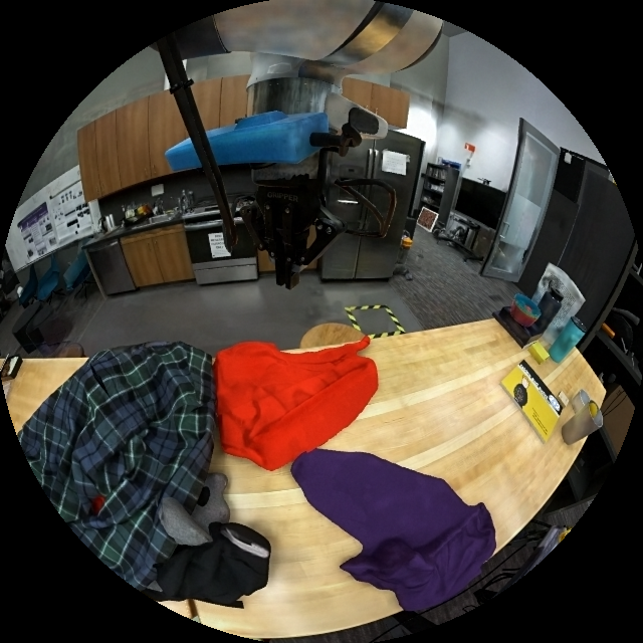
Comparing the dark water bottle at (x=552, y=300) with the black cloth garment at (x=230, y=559), the object at greater depth is the dark water bottle.
Comparing the purple cloth at (x=429, y=527) with the spot at (x=289, y=310), the object at greater depth is the spot at (x=289, y=310).
Comparing the red cloth garment at (x=260, y=428) with the yellow paperback book at (x=527, y=399), the object at greater depth is the yellow paperback book.
Comparing the spot at (x=156, y=426) with the black box at (x=530, y=337), the object at greater depth is the black box at (x=530, y=337).
Comparing the spot at (x=369, y=114) with the spot at (x=267, y=140), the object at greater depth is the spot at (x=369, y=114).
The depth of the spot at (x=304, y=186) is 17.7 cm.
